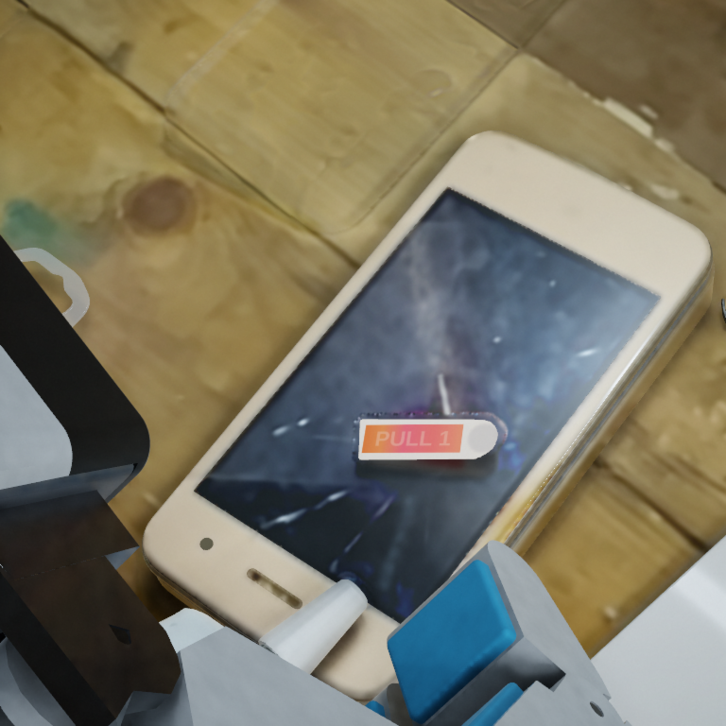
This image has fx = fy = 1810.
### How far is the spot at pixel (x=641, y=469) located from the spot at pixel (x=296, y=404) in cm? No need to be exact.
8 cm

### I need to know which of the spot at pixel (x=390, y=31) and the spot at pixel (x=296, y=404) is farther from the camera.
the spot at pixel (x=390, y=31)

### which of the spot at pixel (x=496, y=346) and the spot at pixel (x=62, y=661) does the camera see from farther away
the spot at pixel (x=496, y=346)

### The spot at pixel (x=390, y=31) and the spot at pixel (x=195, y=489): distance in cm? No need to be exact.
15 cm

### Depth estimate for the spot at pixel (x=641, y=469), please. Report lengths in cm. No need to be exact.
40 cm

